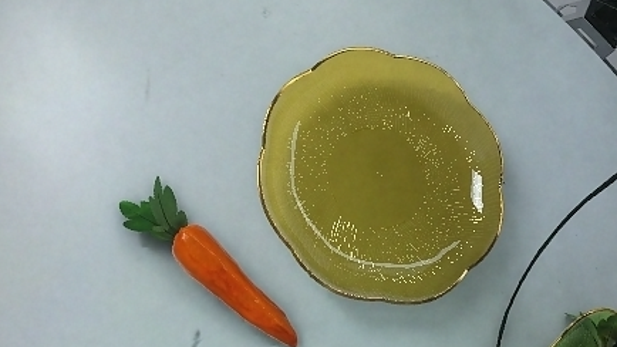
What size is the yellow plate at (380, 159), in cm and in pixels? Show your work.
Physical size ~ 24.5 cm
Edge pixels: (301, 73), (460, 280)
Size in the image = sqrt((460 - 301)**2 + (280 - 73)**2) = 261 px
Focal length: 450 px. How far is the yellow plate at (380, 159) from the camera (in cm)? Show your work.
Distance from the camera = focal length * physical size / size in the image = 450 * 24.5 / 261 = 42.2 cm
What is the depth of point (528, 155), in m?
0.46
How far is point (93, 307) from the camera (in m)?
0.39
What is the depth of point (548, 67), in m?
0.49
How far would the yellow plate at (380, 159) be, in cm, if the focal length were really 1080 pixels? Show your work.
Distance from the camera = focal length * physical size / size in the image = 1080 * 24.5 / 261 = 101.4 cm
